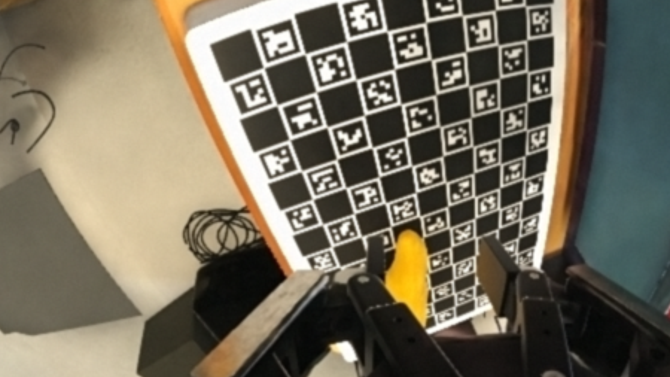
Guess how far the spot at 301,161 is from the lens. 19.0 cm.
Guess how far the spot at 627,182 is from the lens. 20.1 cm.
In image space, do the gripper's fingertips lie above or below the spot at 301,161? Below.
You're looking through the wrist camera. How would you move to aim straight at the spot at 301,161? Left: 6.4 cm and up: 3.6 cm.
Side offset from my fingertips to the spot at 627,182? Right: 13.7 cm.
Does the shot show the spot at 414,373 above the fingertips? No.
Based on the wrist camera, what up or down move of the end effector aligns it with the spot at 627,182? Up: 2.5 cm.
